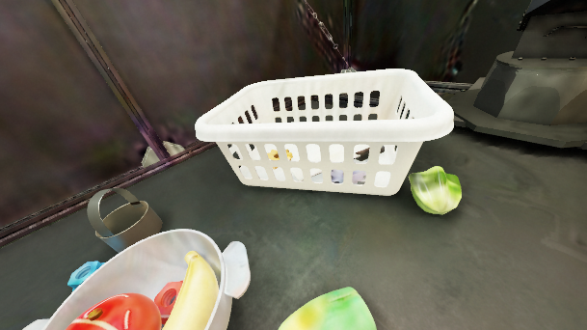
which is deeper the metallic cookie cutter located at [142, 226] or the white basket located at [434, 118]
metallic cookie cutter
Tell me the distance from the viewpoint to the green toy located at [438, 196]. (in inches) Leave out the unit.
7.7
Need the camera-distance difference: the spot at pixel [296, 45] minus the spot at pixel [33, 42]. (in inches) Leave out the unit.
10.2
Is it the spot at pixel [150, 139] or the spot at pixel [551, 154] that's closer to the camera?
spot at pixel [551, 154]
Measure how far the metallic cookie cutter located at [142, 226] and the spot at pixel [148, 169] are from each other. (in inches) Leave out the unit.
6.7
